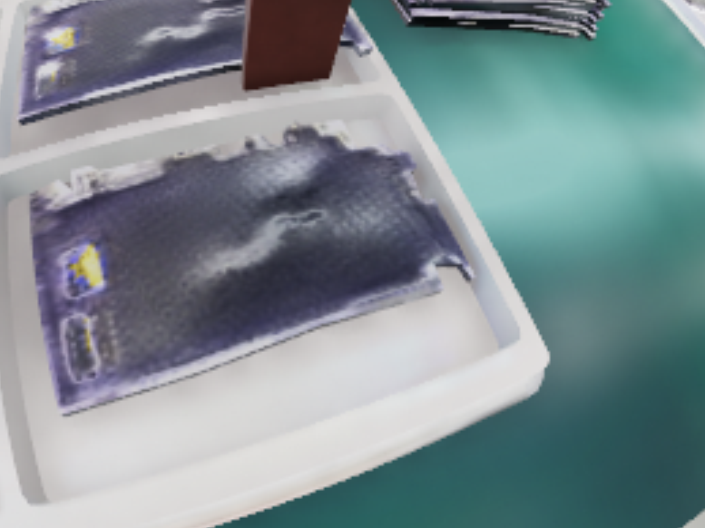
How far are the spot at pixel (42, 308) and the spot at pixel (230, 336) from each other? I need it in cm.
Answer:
Approx. 4 cm.
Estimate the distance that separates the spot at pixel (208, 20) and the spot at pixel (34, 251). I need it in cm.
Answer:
Approx. 8 cm.
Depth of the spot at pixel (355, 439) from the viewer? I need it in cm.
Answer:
Approx. 8 cm.
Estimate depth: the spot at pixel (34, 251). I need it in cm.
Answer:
Approx. 9 cm.
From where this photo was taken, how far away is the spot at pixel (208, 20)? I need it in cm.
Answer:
Approx. 12 cm.
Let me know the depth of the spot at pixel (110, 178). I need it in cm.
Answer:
Approx. 10 cm.
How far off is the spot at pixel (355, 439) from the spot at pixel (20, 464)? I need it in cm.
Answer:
Approx. 6 cm.
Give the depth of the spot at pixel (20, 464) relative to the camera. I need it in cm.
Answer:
Approx. 7 cm.
